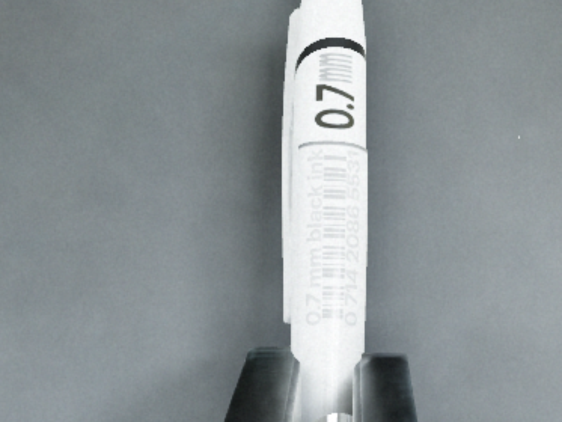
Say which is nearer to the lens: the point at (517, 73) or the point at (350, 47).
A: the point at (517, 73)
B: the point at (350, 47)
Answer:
B
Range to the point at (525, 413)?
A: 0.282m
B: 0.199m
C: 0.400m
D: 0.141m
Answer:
D
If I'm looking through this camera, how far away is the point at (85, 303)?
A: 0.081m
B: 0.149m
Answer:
B
